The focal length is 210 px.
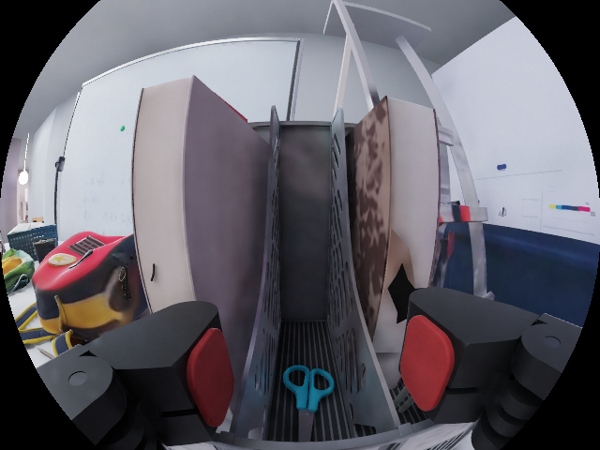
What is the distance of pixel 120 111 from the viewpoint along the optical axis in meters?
0.707

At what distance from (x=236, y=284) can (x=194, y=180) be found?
9.5 centimetres

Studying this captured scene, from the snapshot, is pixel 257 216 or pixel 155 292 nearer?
pixel 155 292

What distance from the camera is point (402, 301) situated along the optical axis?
5.36 inches

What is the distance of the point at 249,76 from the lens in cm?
79.3

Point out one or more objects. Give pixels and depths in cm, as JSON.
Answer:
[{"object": "small blue scissors", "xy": [303, 416], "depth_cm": 12.6}]

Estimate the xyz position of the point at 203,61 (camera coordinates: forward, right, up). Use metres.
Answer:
(0.743, -0.489, 0.832)

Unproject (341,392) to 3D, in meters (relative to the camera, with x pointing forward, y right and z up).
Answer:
(0.162, 0.043, -0.173)

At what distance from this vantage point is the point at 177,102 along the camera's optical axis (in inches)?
3.42

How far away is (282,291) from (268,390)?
15.9cm

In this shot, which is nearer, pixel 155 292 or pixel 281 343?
pixel 155 292

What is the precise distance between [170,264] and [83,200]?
1.366 metres

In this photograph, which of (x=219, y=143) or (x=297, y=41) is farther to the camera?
(x=297, y=41)

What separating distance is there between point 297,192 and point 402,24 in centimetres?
115.6

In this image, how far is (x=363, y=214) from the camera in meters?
0.183

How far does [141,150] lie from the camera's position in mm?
91

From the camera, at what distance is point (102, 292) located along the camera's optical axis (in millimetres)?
189

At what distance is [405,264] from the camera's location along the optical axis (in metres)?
0.134
